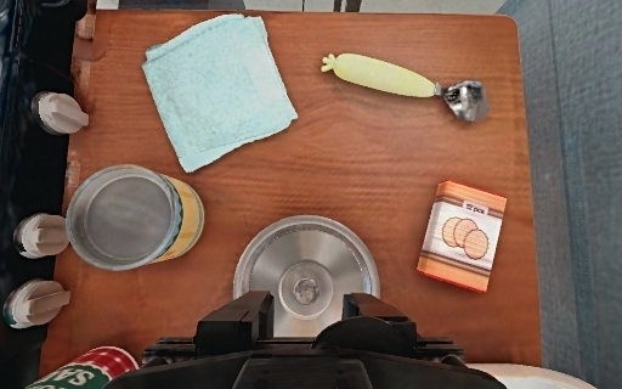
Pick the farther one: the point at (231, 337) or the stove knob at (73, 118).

The stove knob at (73, 118).

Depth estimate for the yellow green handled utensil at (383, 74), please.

21.8 cm.

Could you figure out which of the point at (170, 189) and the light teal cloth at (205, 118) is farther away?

The light teal cloth at (205, 118).

